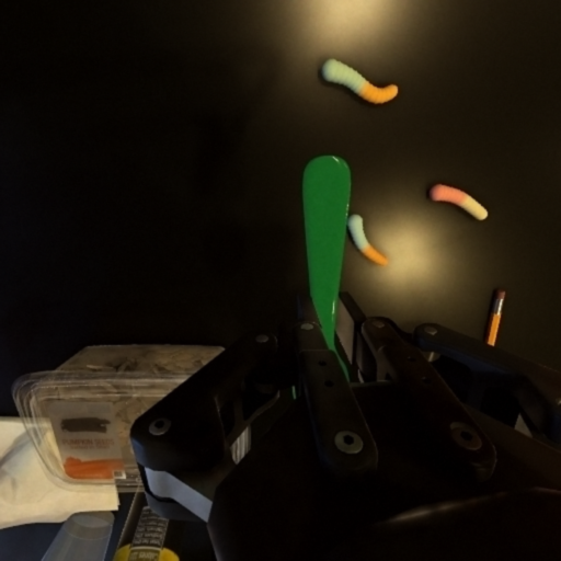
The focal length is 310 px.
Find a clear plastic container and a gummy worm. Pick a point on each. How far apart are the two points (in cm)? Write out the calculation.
Clear plastic container: pixel (141, 355), depth: about 28.1 cm
Gummy worm: pixel (331, 71), depth: about 20.0 cm
Difference in the image plane: about 25.8 cm
Depth difference = 28.1 - 20.0 = 8.1 cm
Total distance = sqrt(difference in the image plane^2 + depth difference^2) = sqrt(25.8^2 + 8.1^2) = 27.0 cm
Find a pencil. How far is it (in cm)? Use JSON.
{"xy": [495, 316], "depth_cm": 30.1}
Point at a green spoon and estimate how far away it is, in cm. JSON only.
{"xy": [329, 182], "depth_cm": 14.2}
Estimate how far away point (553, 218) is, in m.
0.27
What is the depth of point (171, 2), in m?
0.19
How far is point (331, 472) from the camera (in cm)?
6.4
